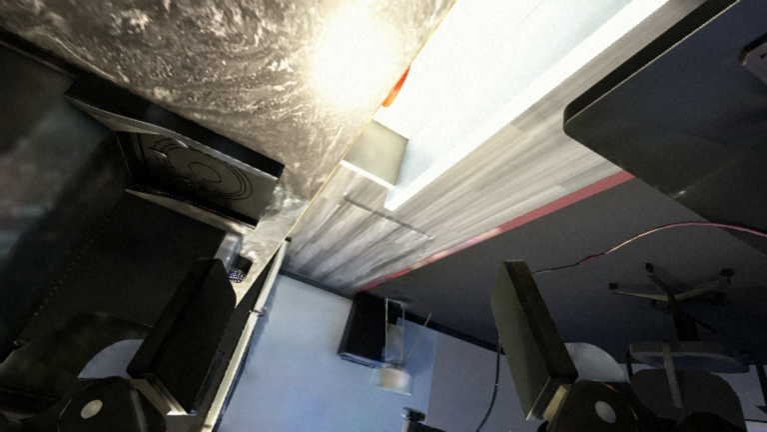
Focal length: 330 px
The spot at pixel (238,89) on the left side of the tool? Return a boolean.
True
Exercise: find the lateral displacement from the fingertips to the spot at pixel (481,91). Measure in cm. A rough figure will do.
My estimate is 13 centimetres to the right.
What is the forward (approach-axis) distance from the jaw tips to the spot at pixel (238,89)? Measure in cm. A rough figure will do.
Looks like 28 centimetres.
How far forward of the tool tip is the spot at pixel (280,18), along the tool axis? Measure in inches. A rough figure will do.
That'd be 9 inches.
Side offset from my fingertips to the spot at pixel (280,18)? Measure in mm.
Just about 80 millimetres to the left.
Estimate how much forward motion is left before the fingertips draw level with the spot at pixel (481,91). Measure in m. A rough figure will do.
0.34 metres.
